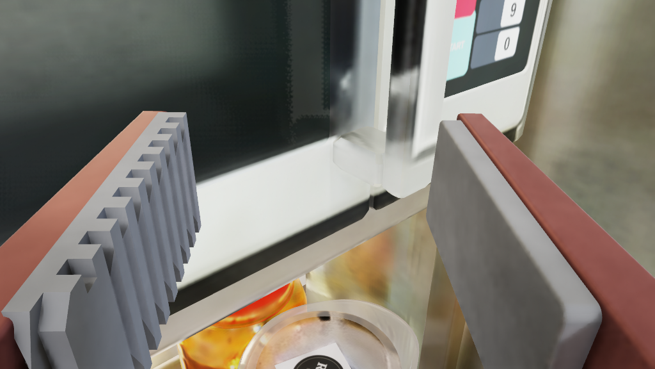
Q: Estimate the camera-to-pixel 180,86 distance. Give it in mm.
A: 117 mm.
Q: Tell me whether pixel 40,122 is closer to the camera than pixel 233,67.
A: Yes.
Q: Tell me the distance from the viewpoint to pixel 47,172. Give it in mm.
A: 104 mm.
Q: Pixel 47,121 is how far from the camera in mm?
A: 100 mm.
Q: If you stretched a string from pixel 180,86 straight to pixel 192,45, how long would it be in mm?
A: 11 mm.
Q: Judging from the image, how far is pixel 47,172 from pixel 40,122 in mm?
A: 12 mm.
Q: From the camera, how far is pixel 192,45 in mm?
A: 115 mm.
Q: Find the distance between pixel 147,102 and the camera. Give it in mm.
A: 113 mm.
